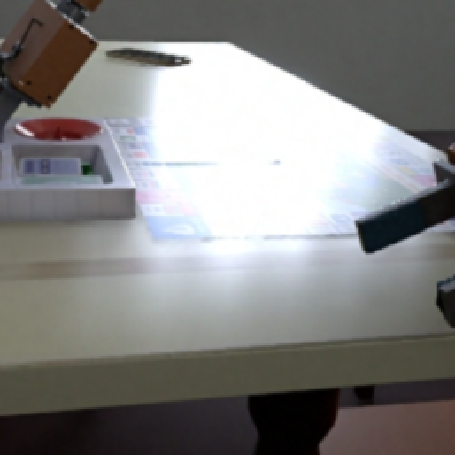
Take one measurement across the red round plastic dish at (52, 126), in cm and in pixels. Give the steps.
Real span ~ 10.1 cm
Opposite edges: (14, 129), (102, 129)
Span in the image = 102 - 14 = 88 px
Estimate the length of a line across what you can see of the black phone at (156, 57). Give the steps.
Real span ~ 16.5 cm
Opposite edges: (111, 51), (189, 63)
Span in the image = sqrt((189 - 111)**2 + (63 - 51)**2) = 79 px
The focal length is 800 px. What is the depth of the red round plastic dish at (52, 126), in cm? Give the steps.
Distance = focal length * real span / span in the image = 800 * 10.1 / 88 = 91.8 cm
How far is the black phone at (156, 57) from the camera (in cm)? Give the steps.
Distance = focal length * real span / span in the image = 800 * 16.5 / 79 = 167.1 cm
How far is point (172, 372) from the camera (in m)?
0.513
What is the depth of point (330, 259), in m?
0.671
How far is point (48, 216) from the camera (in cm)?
72.4
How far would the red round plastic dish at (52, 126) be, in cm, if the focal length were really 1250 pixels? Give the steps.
Distance = focal length * real span / span in the image = 1250 * 10.1 / 88 = 143.5 cm
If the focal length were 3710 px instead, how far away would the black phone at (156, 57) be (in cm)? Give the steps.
Distance = focal length * real span / span in the image = 3710 * 16.5 / 79 = 774.9 cm
